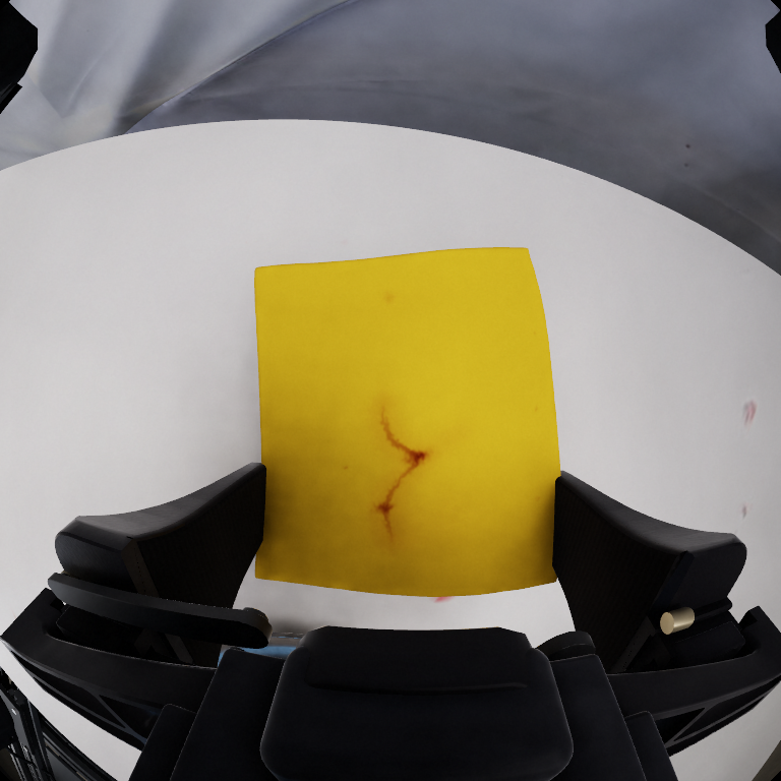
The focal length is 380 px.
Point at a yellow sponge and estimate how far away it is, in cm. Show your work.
Position in the image: (443, 417)
Edge pixels: (260, 422), (557, 421)
Span in the image = sqrt((557 - 260)^2 + (422 - 421)^2) = 297 px
Actual span: about 9.7 cm
Distance from the camera = focal length * actual span / span in the image = 380 * 9.7 / 297 = 12.4 cm
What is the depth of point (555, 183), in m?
0.219
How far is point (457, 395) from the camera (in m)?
0.115
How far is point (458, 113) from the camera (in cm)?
46.4
